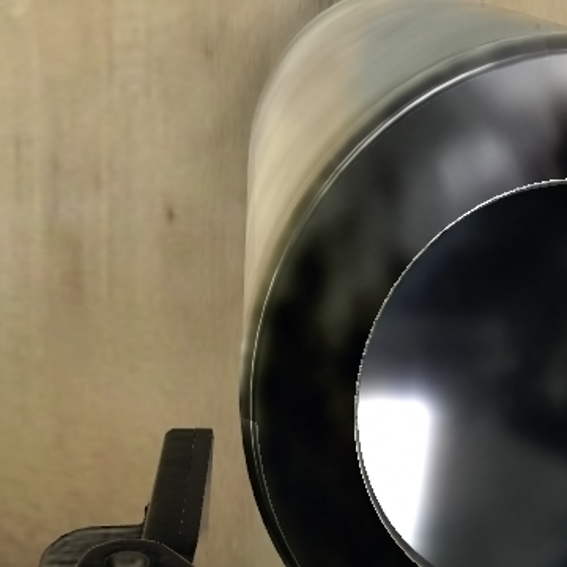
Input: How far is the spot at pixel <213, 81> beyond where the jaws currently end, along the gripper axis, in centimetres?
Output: about 12.8 centimetres
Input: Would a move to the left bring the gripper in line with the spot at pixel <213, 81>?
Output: yep
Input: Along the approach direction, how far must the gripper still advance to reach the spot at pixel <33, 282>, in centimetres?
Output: about 12.8 centimetres
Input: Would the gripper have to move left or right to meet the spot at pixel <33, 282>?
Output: left
